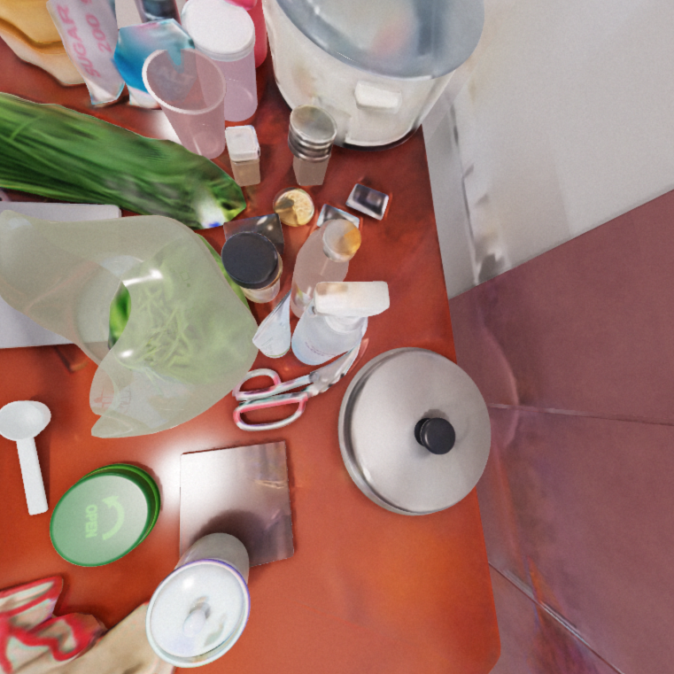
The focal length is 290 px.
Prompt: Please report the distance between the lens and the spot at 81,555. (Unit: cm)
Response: 32.6

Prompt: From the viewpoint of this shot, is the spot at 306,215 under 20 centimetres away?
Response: No.

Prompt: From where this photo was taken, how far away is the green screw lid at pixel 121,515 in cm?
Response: 33.9

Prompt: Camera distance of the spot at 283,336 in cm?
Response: 32.6

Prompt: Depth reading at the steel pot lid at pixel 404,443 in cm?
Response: 40.4

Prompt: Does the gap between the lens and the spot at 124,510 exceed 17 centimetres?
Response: Yes.

